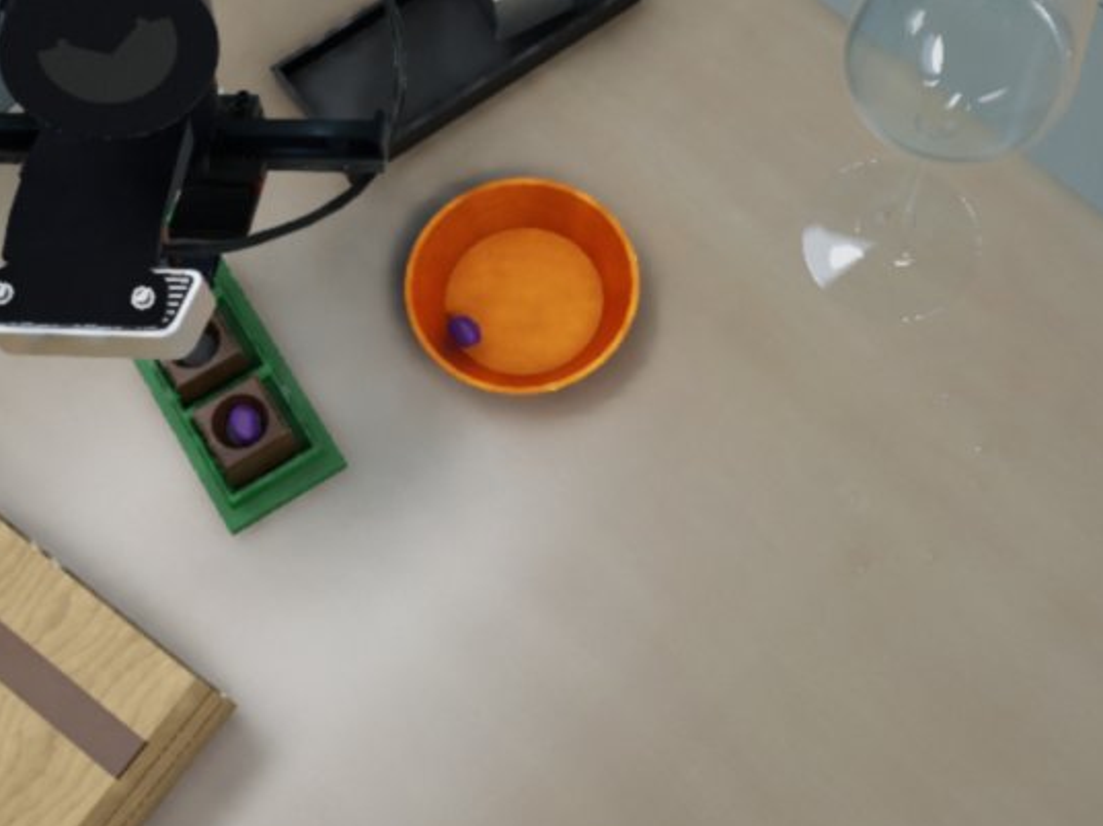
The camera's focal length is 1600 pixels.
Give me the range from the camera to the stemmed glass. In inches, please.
The depth is 18.6 in.
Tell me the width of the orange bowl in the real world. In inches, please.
That'd be about 3.7 in.
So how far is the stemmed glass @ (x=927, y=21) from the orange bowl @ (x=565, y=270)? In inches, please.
My estimate is 9.0 in.
